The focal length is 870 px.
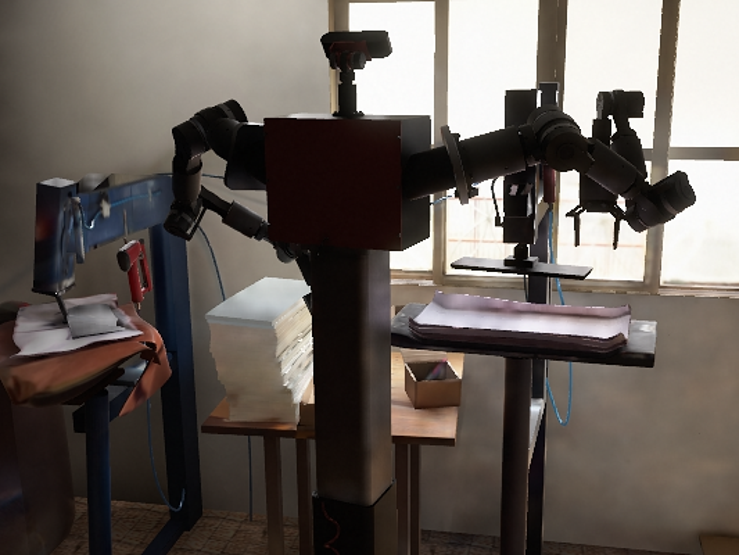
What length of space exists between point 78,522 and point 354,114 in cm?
234.2

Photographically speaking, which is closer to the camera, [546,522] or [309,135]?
[309,135]

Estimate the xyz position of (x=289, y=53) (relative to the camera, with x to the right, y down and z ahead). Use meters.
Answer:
(-0.277, -0.771, 2.989)

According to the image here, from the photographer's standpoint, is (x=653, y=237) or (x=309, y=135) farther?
(x=653, y=237)

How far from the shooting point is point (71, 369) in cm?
228.4

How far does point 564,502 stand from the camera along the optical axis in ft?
10.426

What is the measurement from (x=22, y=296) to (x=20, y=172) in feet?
1.605

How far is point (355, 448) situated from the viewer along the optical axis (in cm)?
193.1

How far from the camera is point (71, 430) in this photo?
3.536 meters

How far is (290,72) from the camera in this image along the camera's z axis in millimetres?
3004

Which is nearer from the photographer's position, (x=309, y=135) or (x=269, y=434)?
(x=309, y=135)

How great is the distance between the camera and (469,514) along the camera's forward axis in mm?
3266

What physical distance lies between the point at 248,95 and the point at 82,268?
37.72 inches

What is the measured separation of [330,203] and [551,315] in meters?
0.834

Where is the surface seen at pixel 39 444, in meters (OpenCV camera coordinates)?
(-1.139, 0.577, 3.005)

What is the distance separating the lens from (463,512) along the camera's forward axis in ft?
10.727

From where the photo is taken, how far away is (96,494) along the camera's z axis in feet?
8.591
